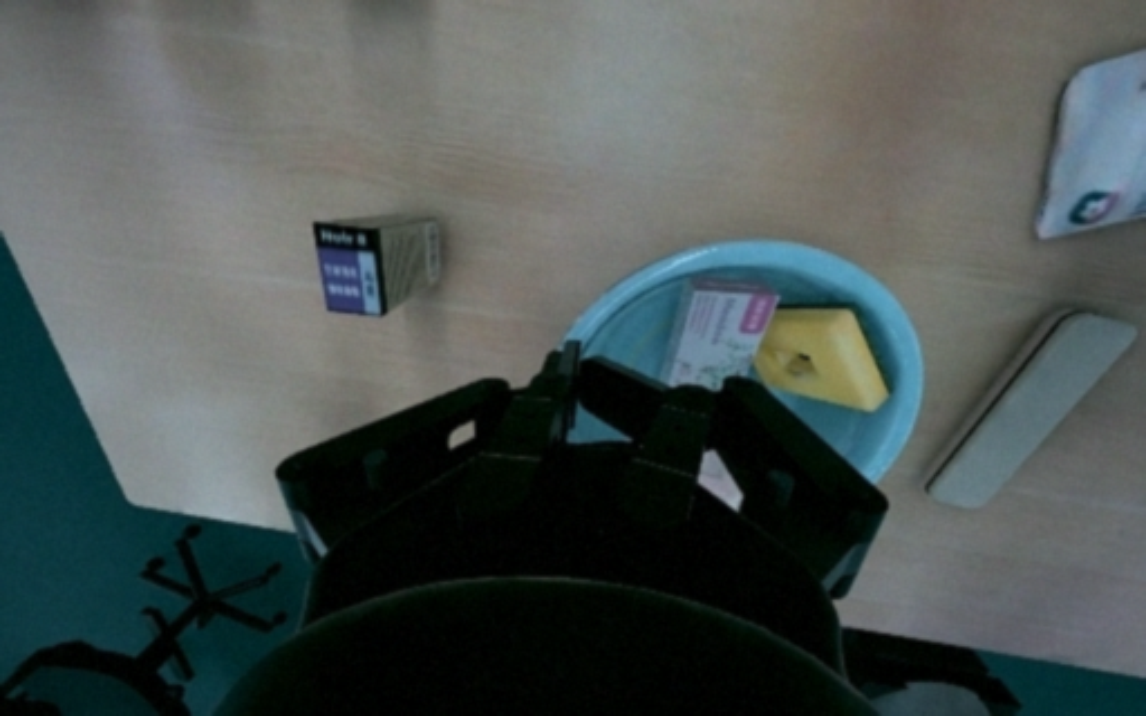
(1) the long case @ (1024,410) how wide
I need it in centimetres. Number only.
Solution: 5.4
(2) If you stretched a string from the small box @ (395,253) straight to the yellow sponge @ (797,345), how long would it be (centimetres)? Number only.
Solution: 24.9
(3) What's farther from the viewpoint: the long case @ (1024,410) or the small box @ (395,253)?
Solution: long case
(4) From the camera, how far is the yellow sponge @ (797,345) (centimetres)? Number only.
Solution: 22.7
